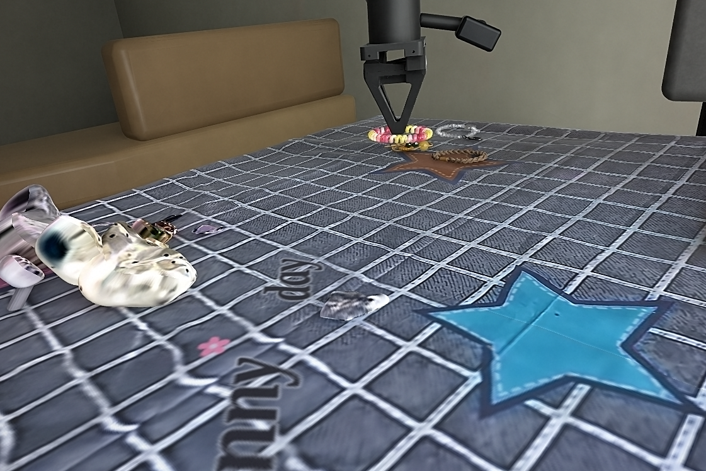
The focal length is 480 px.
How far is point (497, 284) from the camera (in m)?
0.308
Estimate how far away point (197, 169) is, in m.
0.651
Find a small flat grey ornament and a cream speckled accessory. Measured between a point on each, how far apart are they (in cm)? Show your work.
Small flat grey ornament: at (347, 307), depth ≈ 29.2 cm
Cream speckled accessory: at (106, 279), depth ≈ 31.7 cm
Gap in the image plane ≈ 15.9 cm
Depth gap = 31.7 − 29.2 = 2.5 cm
Total distance = √(gap in the image plane² + depth gap²) = √(15.9² + 2.5²) = 16.1 cm
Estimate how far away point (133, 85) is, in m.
2.122
